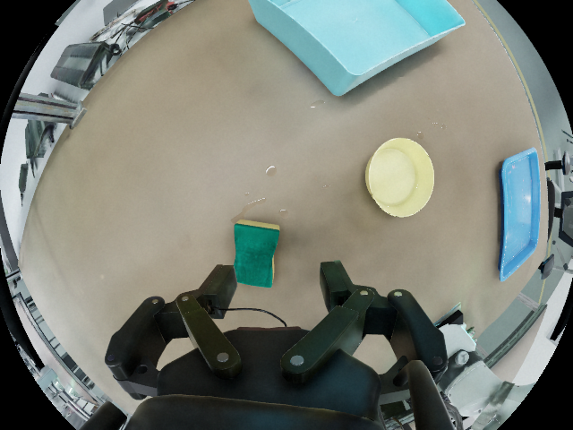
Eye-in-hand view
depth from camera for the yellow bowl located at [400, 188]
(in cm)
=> 30.6 cm
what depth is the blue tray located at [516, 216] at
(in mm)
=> 316 mm
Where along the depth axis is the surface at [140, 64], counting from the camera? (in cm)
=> 27.4 cm
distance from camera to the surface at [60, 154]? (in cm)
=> 30.7 cm
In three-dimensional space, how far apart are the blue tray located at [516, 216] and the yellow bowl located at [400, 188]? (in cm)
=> 44.7 cm
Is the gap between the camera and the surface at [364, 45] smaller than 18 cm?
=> no
